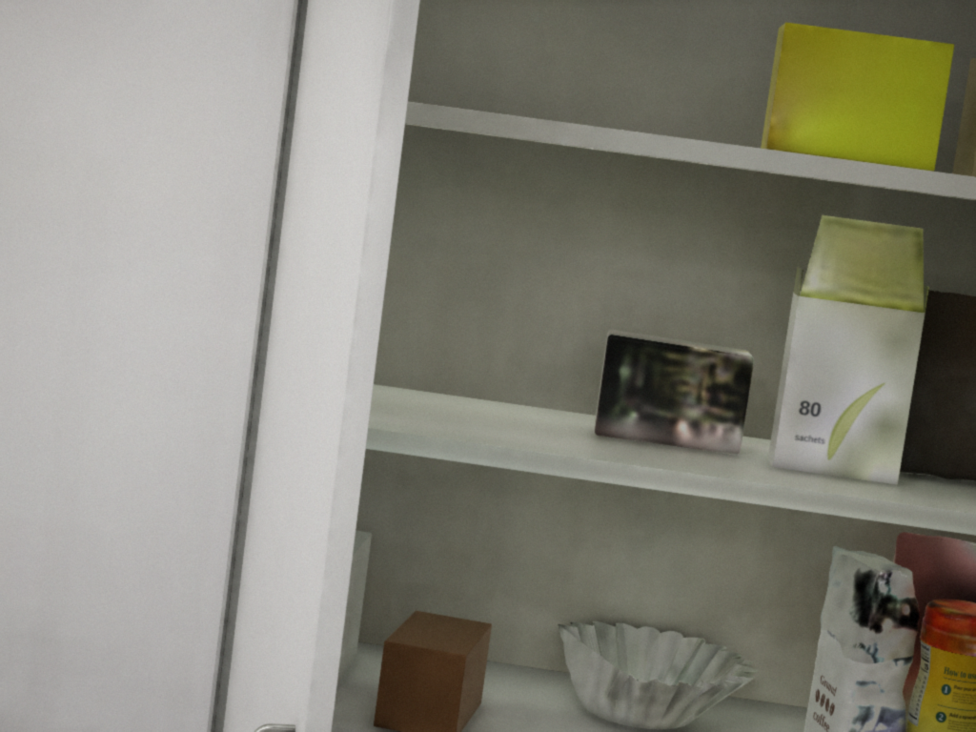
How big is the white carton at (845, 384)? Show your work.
Actual size ~ 23.5 cm
Opposite edges: (832, 475), (871, 222)
Size in the image = sqrt((871 - 832)**2 + (475 - 222)**2) = 256 px
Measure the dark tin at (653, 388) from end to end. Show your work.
Actual size ~ 14.1 cm
Opposite edges: (600, 381), (748, 403)
Size in the image = sqrt((748 - 600)**2 + (403 - 381)**2) = 150 px
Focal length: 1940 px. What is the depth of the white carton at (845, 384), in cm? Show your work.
Distance from the camera = focal length * actual size / size in the image = 1940 * 23.5 / 256 = 178.1 cm
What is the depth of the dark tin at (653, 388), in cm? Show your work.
Distance from the camera = focal length * actual size / size in the image = 1940 * 14.1 / 150 = 182.4 cm
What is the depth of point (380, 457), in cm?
201.1
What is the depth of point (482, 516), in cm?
201.1
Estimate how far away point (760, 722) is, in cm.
193.4
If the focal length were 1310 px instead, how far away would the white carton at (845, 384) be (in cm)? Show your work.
Distance from the camera = focal length * actual size / size in the image = 1310 * 23.5 / 256 = 120.3 cm
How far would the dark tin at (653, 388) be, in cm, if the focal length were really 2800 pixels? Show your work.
Distance from the camera = focal length * actual size / size in the image = 2800 * 14.1 / 150 = 263.2 cm
